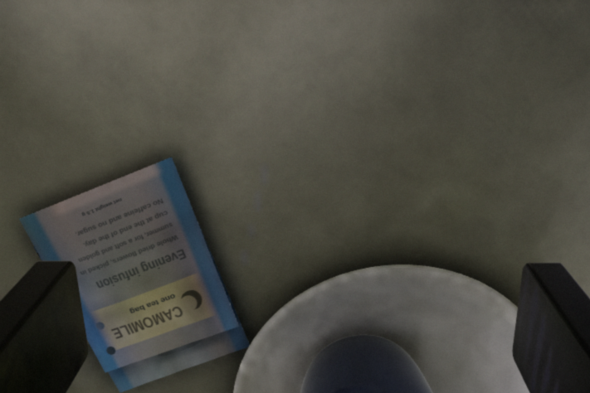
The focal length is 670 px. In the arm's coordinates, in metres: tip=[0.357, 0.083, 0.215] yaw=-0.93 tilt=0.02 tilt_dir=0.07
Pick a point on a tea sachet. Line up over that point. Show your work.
Tea sachet: pixel (120, 261)
Where the gripper would land: (305, 142)
Offset right in the image ≈ -0.077 m
Offset up in the image ≈ -0.048 m
Image right, in the arm's axes = (cos(yaw), sin(yaw)) = (cos(-0.93), sin(-0.93)) = (0.598, -0.802)
Image up, in the arm's axes = (-sin(yaw), cos(yaw)) = (0.802, 0.598)
Move = offset right × image right + offset up × image up = -0.077 × (0.598, -0.802) + (-0.048) × (0.802, 0.598) = (-0.085, 0.033) m
New position = tip + move = (0.357, 0.083) + (-0.085, 0.033) = (0.272, 0.116) m
Distance to move = √((-0.085)² + 0.033²) = 0.091 m
Lined up already (within 0.02 m)? 0.091 ≥ 0.02, so no
